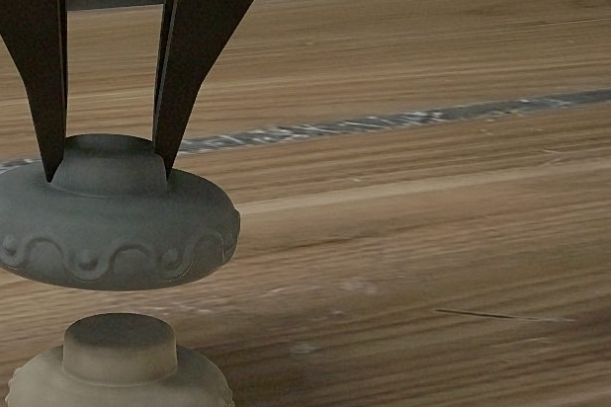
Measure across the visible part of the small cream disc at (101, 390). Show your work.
True size ≈ 5.1 cm
Edge pixels: (9, 390), (232, 390)
Apparent size = 232 - 9 = 223 px
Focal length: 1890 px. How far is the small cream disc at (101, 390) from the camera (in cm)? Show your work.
Distance from the camera = focal length · true size / apparent size = 1890 · 5.1 / 223 = 43.2 cm
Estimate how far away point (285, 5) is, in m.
0.973
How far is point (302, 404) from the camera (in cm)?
46.5
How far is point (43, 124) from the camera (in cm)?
41.2
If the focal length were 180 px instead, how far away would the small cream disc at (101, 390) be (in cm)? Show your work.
Distance from the camera = focal length · true size / apparent size = 180 · 5.1 / 223 = 4.1 cm
